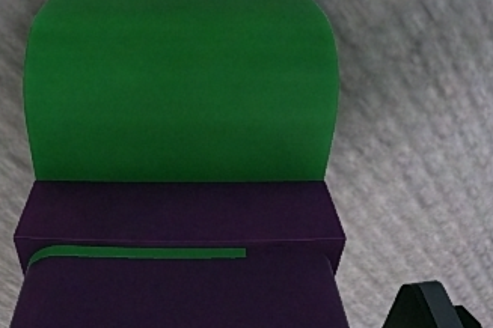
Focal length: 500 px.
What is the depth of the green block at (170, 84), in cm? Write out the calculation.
True span ≈ 6.3 cm
Edges: (22, 84), (338, 84)
Span in the image = 338 − 22 = 316 px
Depth = focal length × true span ÷ span in the image = 500 × 6.3 ÷ 316 = 10.0 cm
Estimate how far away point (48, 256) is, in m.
0.085
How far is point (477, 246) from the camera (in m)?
0.168
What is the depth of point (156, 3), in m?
0.107
